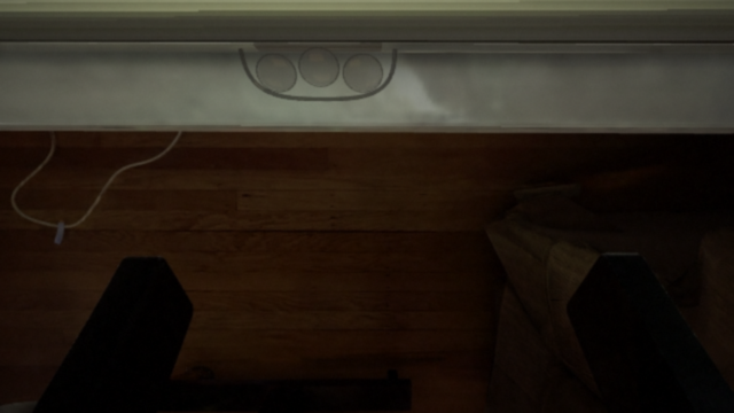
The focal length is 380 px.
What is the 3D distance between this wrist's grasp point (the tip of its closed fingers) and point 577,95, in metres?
0.121

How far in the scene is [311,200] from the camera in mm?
952

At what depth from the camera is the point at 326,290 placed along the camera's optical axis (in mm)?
983

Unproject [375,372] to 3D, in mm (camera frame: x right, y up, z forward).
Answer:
(23, -442, 1014)

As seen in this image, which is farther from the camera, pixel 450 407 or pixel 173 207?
pixel 450 407

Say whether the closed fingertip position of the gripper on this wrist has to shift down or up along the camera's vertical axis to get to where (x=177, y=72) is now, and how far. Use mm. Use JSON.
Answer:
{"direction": "up", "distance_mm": 62}

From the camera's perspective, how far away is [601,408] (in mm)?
535

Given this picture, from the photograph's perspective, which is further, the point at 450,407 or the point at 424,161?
the point at 450,407

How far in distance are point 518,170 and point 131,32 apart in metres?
0.937

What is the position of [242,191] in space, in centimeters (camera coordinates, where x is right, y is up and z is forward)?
(-31.0, 3.9, 94.8)

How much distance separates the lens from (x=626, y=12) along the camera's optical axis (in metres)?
0.103

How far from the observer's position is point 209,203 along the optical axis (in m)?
0.952

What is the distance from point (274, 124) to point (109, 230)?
39.75 inches

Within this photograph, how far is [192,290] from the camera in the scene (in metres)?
0.982

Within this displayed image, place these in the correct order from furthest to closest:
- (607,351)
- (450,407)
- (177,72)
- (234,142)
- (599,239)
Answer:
(450,407)
(234,142)
(599,239)
(177,72)
(607,351)

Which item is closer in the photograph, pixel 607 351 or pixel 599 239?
pixel 607 351

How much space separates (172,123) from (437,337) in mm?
960

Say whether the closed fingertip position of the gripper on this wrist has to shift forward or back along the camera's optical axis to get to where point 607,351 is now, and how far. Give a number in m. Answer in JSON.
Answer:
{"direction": "back", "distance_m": 0.018}

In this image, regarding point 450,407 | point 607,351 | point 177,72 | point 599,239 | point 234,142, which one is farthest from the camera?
point 450,407

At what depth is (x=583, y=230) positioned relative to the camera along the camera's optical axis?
721 millimetres

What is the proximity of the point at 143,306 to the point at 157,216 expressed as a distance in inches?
39.87

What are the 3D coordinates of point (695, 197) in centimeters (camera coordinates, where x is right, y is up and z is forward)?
(82.5, 2.2, 95.4)

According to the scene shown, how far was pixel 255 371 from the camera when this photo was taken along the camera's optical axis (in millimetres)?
1012

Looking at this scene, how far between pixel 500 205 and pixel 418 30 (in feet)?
2.934

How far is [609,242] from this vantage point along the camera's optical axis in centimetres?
59.8

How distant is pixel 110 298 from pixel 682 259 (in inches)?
25.49

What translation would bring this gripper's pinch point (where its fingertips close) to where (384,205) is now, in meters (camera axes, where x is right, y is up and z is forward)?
(0.041, 0.008, 0.863)
